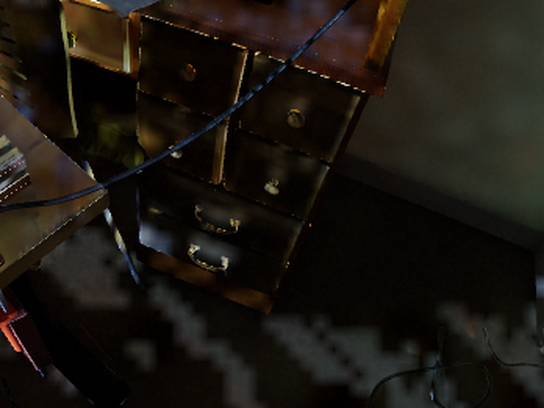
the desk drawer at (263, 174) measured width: 16.6 centimetres
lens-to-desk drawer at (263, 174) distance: 83.0 centimetres
